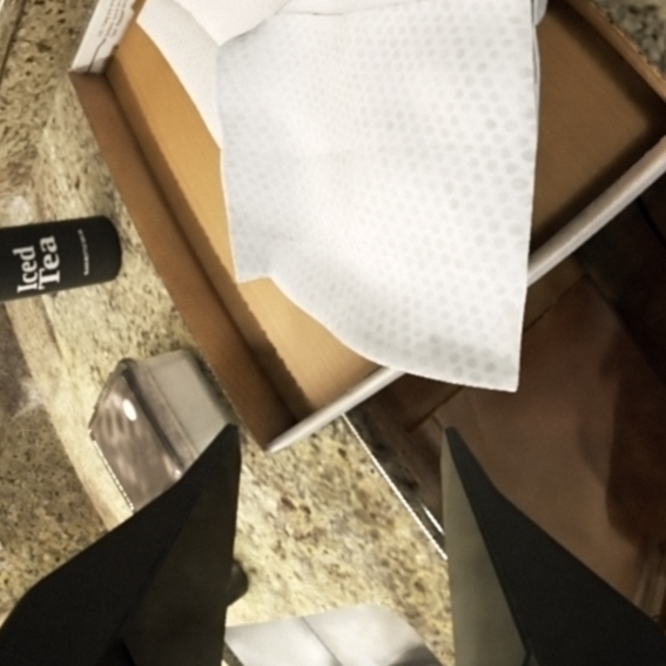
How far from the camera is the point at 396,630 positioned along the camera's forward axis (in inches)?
24.96

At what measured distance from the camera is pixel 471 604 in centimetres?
9.7

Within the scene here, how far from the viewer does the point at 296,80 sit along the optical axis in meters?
0.249

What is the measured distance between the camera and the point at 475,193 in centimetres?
18.1

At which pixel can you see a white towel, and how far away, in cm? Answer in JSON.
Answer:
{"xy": [372, 66], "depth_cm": 20.0}

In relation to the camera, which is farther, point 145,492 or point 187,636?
point 145,492

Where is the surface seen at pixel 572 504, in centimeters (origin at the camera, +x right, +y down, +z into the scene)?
(24.2, 18.8, 50.1)

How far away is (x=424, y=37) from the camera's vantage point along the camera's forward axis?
17.8 cm

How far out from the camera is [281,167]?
277 millimetres

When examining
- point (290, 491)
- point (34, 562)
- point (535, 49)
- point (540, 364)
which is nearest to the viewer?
point (535, 49)

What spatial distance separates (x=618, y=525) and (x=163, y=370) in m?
0.508

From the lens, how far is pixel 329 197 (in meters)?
0.253

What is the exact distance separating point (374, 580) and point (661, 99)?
1.269ft

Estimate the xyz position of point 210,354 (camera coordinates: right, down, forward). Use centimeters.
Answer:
(-8.9, 1.7, 38.3)

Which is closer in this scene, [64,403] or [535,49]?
[535,49]

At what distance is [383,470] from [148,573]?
0.955 feet

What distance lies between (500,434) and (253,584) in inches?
11.71

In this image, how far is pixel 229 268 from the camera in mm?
395
